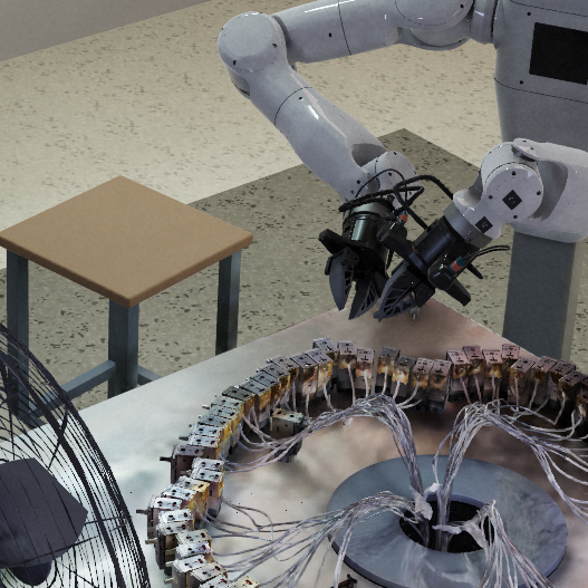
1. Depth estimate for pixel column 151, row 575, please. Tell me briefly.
Roughly 9.9 feet.
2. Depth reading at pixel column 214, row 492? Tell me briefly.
About 10.1 feet.
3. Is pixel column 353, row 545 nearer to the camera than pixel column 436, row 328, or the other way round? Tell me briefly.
pixel column 353, row 545
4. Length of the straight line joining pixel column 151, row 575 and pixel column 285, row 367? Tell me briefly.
It comes to 1.4 feet.
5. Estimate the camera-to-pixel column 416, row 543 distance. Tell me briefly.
It's about 10.1 feet away.
